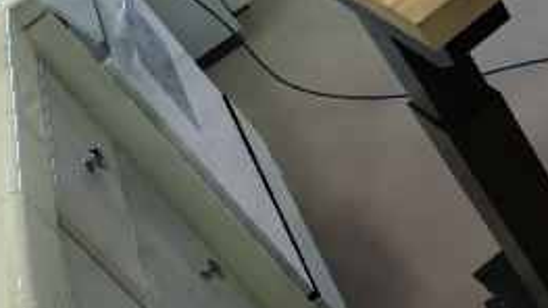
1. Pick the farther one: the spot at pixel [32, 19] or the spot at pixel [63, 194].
the spot at pixel [32, 19]
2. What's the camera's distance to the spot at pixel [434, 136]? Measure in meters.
1.23 m
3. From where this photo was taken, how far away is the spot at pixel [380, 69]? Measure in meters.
2.51 m
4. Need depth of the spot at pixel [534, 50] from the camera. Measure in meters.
2.22 m
